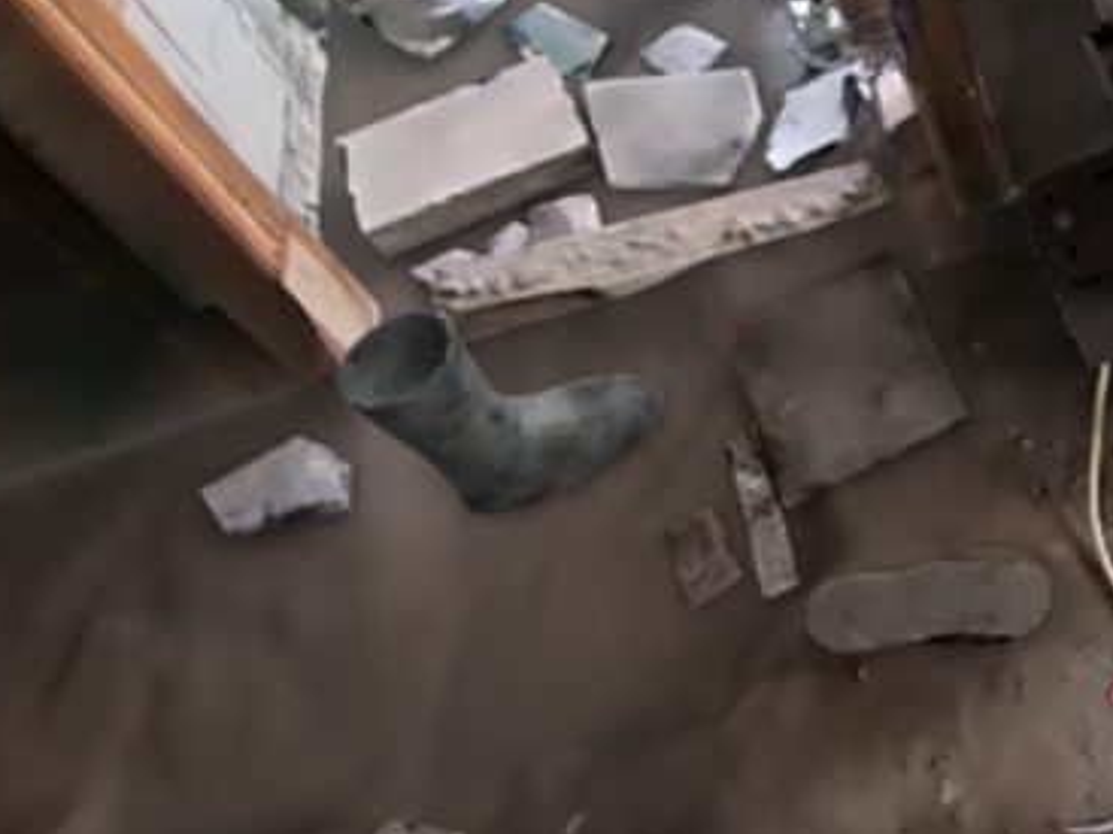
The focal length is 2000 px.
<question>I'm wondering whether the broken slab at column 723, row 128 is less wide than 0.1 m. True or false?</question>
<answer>False</answer>
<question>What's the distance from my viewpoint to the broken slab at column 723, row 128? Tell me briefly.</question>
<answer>I'd say 2.6 m.</answer>
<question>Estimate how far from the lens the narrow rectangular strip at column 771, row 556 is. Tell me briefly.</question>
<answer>Depth: 2.3 m.</answer>
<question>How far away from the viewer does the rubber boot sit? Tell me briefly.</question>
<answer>About 2.3 m from the camera.</answer>
